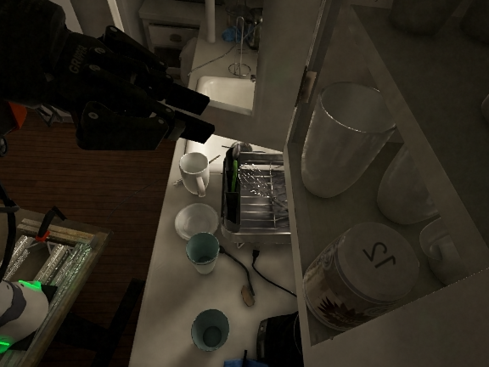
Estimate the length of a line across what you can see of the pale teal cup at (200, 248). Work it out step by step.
Real size ≈ 9.0 cm
Edge pixels: (185, 248), (219, 248)
Size in pixels = 219 - 185 = 34 px
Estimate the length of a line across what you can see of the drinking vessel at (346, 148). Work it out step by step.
Real size ≈ 15.2 cm
Edge pixels: (333, 197), (365, 85)
Size in pixels = √((365 - 333)² + (197 - 85)²) = 116 px
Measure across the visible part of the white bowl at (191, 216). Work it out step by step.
Real size ≈ 13.9 cm
Edge pixels: (174, 225), (218, 215)
Size in pixels = √((218 - 174)² + (225 - 215)²) = 45 px
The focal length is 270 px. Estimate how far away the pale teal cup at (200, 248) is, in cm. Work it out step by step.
Distance from the camera = focal length × real size / size in pixels = 270 × 9.0 / 34 = 71.5 cm
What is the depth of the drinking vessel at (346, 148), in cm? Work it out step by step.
Distance from the camera = focal length × real size / size in pixels = 270 × 15.2 / 116 = 35.4 cm
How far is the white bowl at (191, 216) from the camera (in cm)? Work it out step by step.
Distance from the camera = focal length × real size / size in pixels = 270 × 13.9 / 45 = 83.4 cm
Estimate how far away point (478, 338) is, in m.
0.099
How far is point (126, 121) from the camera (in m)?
0.186
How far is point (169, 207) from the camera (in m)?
0.943
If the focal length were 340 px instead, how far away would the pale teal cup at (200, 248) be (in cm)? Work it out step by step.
Distance from the camera = focal length × real size / size in pixels = 340 × 9.0 / 34 = 90.0 cm
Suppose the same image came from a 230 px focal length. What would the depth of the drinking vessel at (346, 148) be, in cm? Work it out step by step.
Distance from the camera = focal length × real size / size in pixels = 230 × 15.2 / 116 = 30.1 cm
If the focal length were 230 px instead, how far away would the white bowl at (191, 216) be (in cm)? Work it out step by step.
Distance from the camera = focal length × real size / size in pixels = 230 × 13.9 / 45 = 71.0 cm
